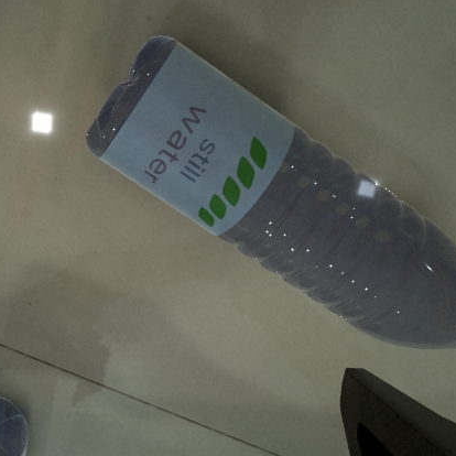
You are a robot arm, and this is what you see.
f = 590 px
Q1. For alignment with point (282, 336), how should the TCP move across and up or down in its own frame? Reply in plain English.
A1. In the gripper's own frame, pointing the fingers straight at point (282, 336) calls for a shift of 89 millimetres right and 159 millimetres down.

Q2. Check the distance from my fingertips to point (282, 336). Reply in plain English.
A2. Straight-line range from the fingertips to point (282, 336): 309 millimetres.

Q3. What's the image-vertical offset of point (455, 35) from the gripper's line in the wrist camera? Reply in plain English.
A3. In the eye-in-hand camera, the up/down gap between the gripper's aim and point (455, 35) is 67 millimetres up.

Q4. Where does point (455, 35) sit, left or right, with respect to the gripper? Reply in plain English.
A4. The side of the gripper that point (455, 35) is on is the right.

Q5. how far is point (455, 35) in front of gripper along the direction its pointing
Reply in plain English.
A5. Along where the gripper points, the separation between its tips and point (455, 35) is 198 millimetres.

